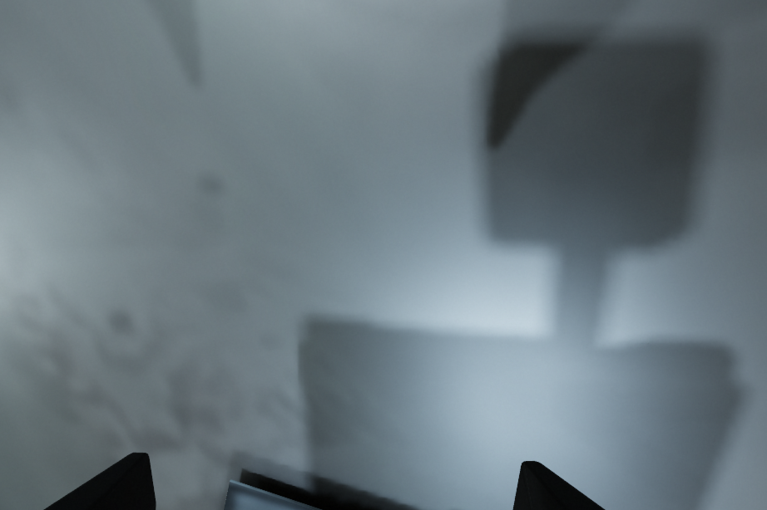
the surface at (600, 309) sideways distance from gripper: Right 7 cm
the surface at (164, 360) offset left or right of the jaws: Left 6 cm
the surface at (279, 252) side relative to gripper (left/right): Left
remaining stroke from the gripper tips to the surface at (600, 309): 6 cm
fingertips to the surface at (164, 360) along approach axis: 8 cm
